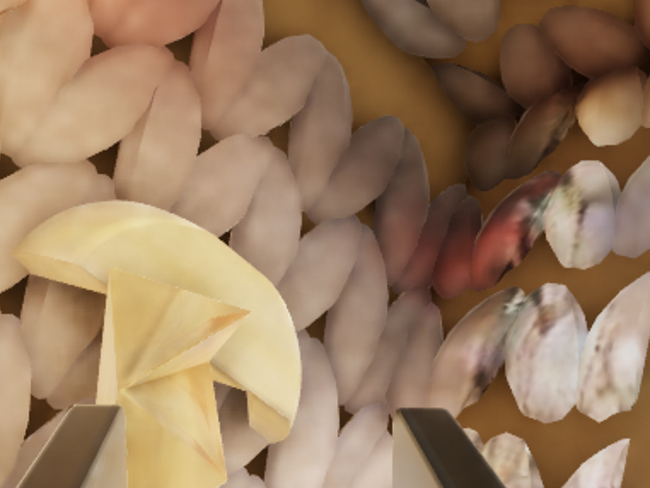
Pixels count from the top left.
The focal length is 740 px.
**Question:** Tell me which of point <422, 75> and point <188, 104> is more distant from the lens. Return JSON.
**Answer:** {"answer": "point <422, 75>"}

**Question:** which of point <110, 234> and point <345, 195> does the camera see from farther away
Return JSON.
**Answer:** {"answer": "point <345, 195>"}

**Question:** Could you estimate how far point <541, 139> is from the camera, in cm? Round it. Return JSON.
**Answer:** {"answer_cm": 22}

**Question:** Point <101, 282> is how far from the camera, in cm? Round it. Return JSON.
**Answer:** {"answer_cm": 13}

**Question:** Can you measure point <345, 195> to point <101, 282>, in cm? Round it. Return JSON.
**Answer:** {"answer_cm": 9}

**Question:** What's the camera depth reading for point <261, 360>, in cm? Round it. Return JSON.
**Answer:** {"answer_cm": 15}

